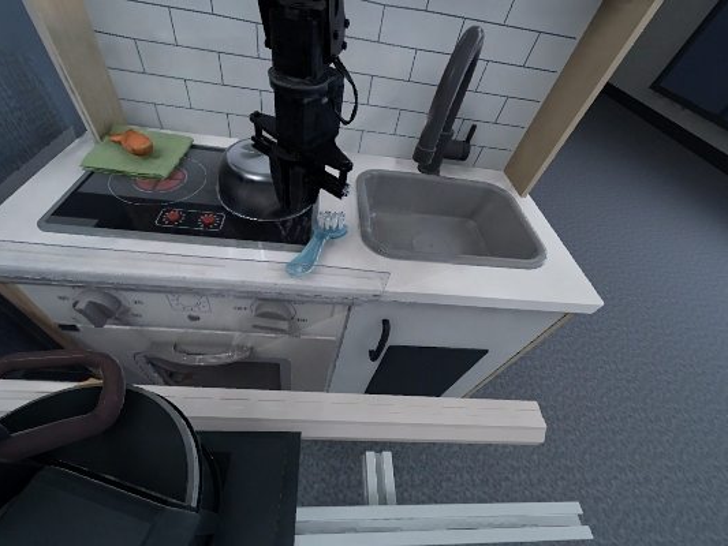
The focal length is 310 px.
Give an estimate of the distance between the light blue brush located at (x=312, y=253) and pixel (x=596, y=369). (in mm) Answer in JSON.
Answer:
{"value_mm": 1207}
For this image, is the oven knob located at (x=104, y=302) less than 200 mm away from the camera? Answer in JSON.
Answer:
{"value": false}
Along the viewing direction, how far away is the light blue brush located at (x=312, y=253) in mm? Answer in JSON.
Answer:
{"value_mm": 325}
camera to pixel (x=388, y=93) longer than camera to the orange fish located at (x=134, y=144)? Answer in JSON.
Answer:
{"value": true}
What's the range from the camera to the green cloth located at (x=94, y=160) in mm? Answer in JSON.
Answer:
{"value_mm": 349}
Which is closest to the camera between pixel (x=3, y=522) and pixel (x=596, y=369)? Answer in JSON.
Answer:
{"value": "pixel (x=3, y=522)"}
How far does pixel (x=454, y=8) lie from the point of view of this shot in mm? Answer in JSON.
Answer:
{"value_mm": 369}
